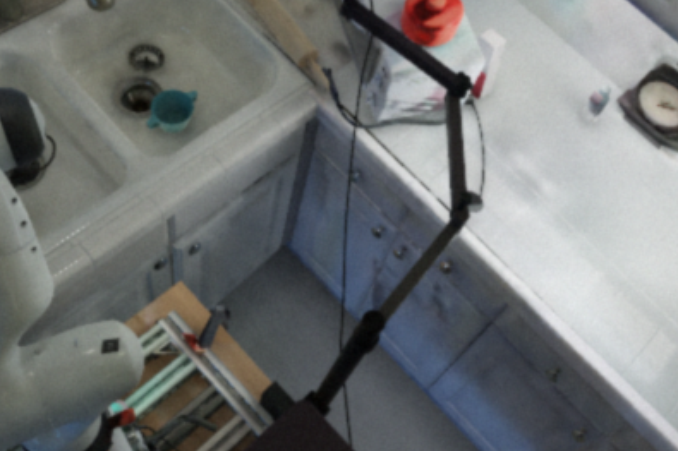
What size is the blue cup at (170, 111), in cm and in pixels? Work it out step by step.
True size ≈ 10.4 cm
Edges: (166, 131), (176, 89)
Size in pixels = √((176 − 166)² + (131 − 89)²) = 43 px
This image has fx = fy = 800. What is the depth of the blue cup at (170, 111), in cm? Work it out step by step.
Depth = focal length × true size ÷ size in pixels = 800 × 10.4 ÷ 43 = 193.5 cm
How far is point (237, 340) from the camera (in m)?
2.384
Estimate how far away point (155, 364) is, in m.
1.434
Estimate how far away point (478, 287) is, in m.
1.761
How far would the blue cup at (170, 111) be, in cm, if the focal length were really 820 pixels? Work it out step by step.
Depth = focal length × true size ÷ size in pixels = 820 × 10.4 ÷ 43 = 198.3 cm
